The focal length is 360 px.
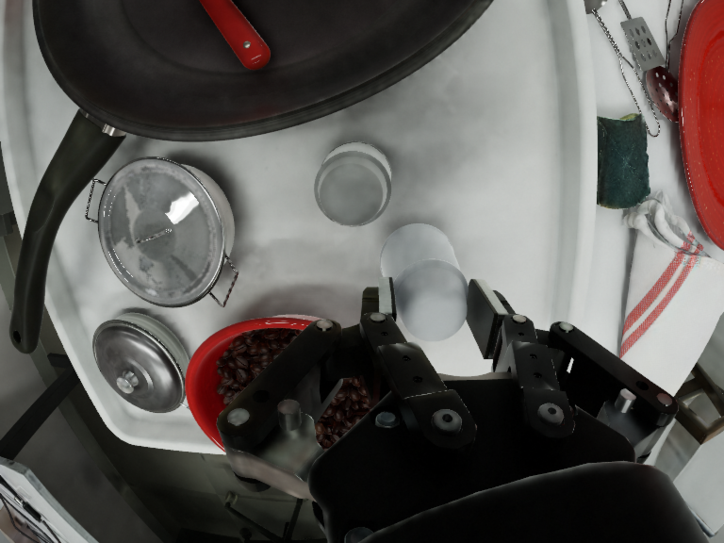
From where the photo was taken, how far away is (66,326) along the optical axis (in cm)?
25.0

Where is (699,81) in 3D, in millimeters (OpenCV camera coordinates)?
(275, -155, 170)

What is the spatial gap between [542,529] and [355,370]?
95 mm

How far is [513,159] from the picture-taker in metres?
0.22

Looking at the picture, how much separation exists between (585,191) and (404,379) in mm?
187

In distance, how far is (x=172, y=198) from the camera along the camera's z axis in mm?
193

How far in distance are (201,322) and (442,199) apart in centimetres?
20.6

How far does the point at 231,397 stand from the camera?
25.6cm

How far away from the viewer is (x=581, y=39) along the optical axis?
6.22 inches

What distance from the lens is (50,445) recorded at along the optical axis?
44.01 inches

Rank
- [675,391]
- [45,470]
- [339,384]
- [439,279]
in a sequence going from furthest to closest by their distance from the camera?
1. [45,470]
2. [675,391]
3. [439,279]
4. [339,384]

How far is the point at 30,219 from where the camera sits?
156 mm

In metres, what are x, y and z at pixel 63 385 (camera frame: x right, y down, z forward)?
(-1.195, 0.455, 1.039)

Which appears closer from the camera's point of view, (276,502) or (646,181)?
(646,181)

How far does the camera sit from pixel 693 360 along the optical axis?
0.23 metres

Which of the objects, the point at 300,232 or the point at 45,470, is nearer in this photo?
the point at 300,232

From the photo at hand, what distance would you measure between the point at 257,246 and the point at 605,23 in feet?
1.00

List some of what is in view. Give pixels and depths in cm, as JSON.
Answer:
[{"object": "round lidded container", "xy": [140, 376], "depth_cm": 24.5}, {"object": "pot", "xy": [227, 233], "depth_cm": 21.7}, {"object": "towel", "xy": [673, 323], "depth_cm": 22.2}]
